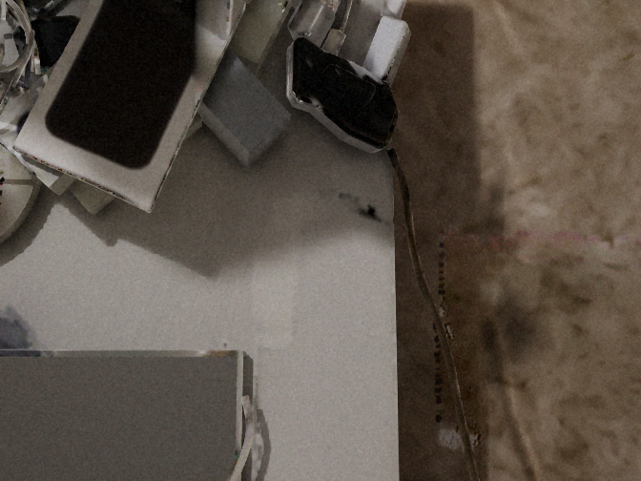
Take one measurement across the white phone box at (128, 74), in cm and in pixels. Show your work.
Physical size ≈ 9.0 cm
Endpoints: (65, 45), (198, 107)
Size in the image = √((198 - 65)² + (107 - 45)²) = 147 px
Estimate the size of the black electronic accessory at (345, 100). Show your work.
Physical size ≈ 8.8 cm
Endpoints: (286, 65), (393, 128)
Size in the image = √((393 - 286)² + (128 - 65)²) = 124 px
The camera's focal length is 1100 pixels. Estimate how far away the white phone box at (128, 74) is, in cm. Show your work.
Depth = focal length · physical size / size in the image = 1100 · 9.0 / 147 = 67.3 cm
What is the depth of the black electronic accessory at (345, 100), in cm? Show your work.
Depth = focal length · physical size / size in the image = 1100 · 8.8 / 124 = 78.1 cm
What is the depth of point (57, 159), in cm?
67.5
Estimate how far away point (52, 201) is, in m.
0.768
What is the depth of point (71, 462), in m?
0.728
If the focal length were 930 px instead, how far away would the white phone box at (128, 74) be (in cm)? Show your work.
Depth = focal length · physical size / size in the image = 930 · 9.0 / 147 = 56.9 cm
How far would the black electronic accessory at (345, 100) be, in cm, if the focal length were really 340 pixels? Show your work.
Depth = focal length · physical size / size in the image = 340 · 8.8 / 124 = 24.1 cm
